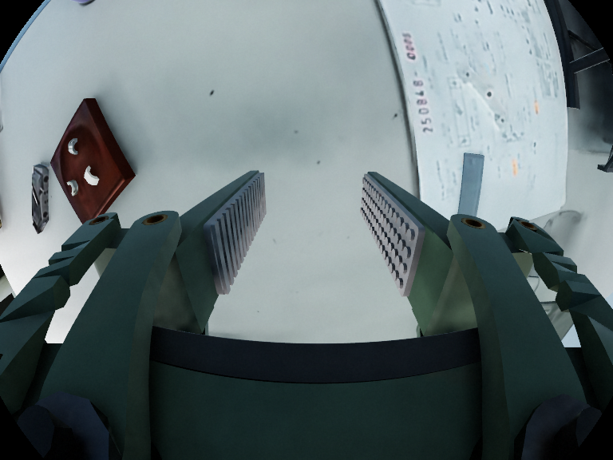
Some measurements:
**Question:** What's the z-distance of the brown wooden block at (100,145) from the camera? Measure in centimeters.
**Answer:** 15.2cm

**Question:** What's the camera's distance to the flat blue-grey plate at (472,185)? Measure in centimeters.
**Answer:** 17.1cm

**Question:** I'm trying to tell which is farther from the camera, the surface at (522,186) or the surface at (412,40).
**Answer:** the surface at (522,186)

**Question:** is the surface at (530,275) further away than 10cm from cam
(yes/no)
**Answer:** yes

**Question:** Compute the depth of the surface at (403,450) in camera coordinates. Measure in centimeters.
**Answer:** 1.2cm

**Question:** What's the distance between the flat blue-grey plate at (472,185) and the brown wooden block at (100,145)? Measure in centimeters.
**Answer:** 33.4cm

